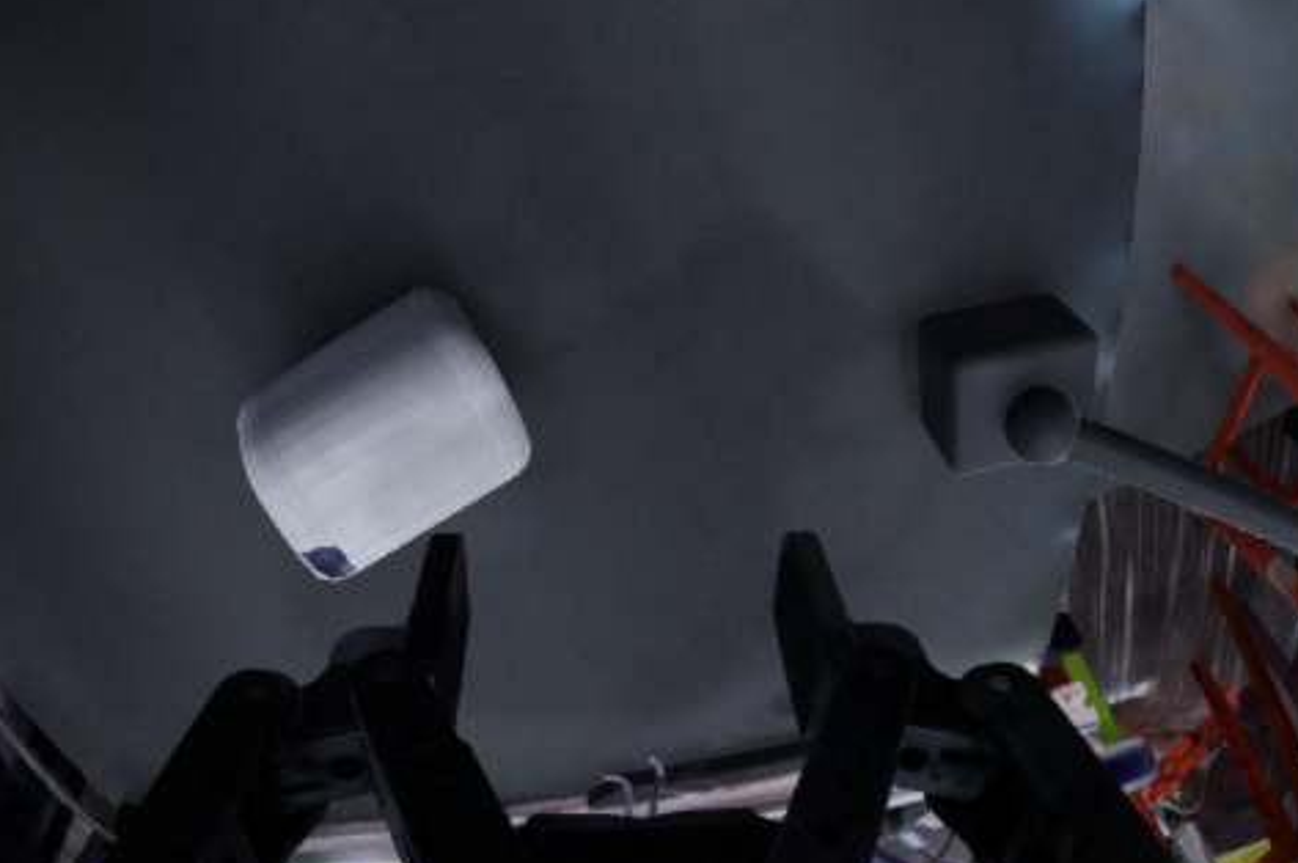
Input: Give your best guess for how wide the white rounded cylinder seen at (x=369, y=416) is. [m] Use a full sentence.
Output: From the image, the width of the white rounded cylinder seen at (x=369, y=416) is estimated at 0.077 m.
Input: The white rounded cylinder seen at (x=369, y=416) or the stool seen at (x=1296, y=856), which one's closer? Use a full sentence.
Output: Looking at the stool seen at (x=1296, y=856) and the white rounded cylinder seen at (x=369, y=416), what sits nearer the lens is the white rounded cylinder.
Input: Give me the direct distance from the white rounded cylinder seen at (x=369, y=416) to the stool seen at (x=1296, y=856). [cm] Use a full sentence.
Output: distance from the white rounded cylinder seen at (x=369, y=416) to the stool seen at (x=1296, y=856) is roughly 176.5 cm
